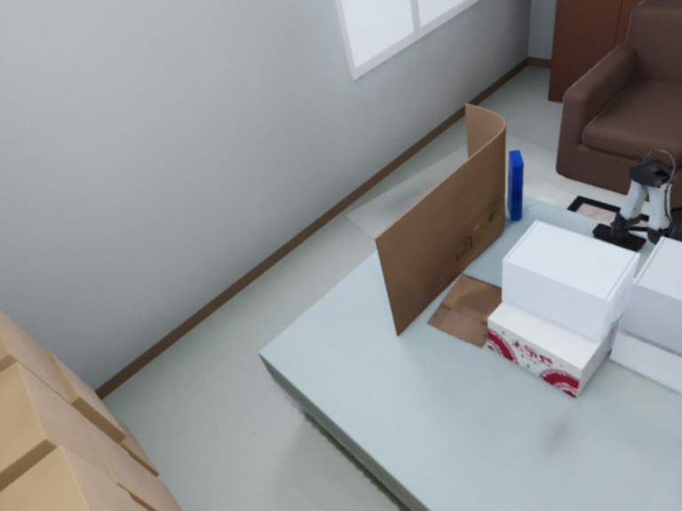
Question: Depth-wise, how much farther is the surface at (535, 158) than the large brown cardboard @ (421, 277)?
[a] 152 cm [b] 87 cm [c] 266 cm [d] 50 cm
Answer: [a]

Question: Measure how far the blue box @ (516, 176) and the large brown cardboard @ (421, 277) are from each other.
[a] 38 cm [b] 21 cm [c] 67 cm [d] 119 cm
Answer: [c]

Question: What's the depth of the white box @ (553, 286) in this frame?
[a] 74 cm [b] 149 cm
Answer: [b]

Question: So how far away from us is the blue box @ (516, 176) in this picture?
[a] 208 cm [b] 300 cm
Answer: [a]

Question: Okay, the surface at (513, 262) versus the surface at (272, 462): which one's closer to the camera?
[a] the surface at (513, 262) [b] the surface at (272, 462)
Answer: [a]

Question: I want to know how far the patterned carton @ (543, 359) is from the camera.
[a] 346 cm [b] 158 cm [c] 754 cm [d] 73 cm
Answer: [b]

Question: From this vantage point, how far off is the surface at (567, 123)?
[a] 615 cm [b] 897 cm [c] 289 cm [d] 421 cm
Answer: [c]

